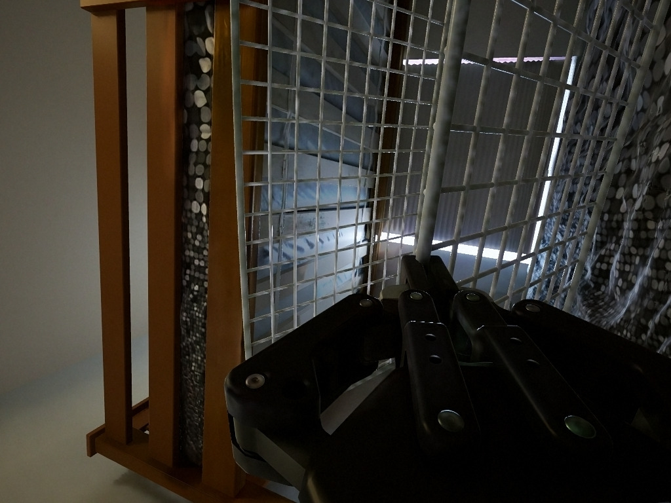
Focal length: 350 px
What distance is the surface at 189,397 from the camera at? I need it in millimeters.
808 millimeters

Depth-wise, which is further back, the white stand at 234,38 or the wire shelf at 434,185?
The white stand

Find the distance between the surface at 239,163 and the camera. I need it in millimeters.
291 millimeters

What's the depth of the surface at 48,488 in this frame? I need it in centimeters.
91.5 centimeters

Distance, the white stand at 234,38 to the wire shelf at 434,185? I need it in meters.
0.207 meters

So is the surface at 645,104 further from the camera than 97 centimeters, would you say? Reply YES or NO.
NO

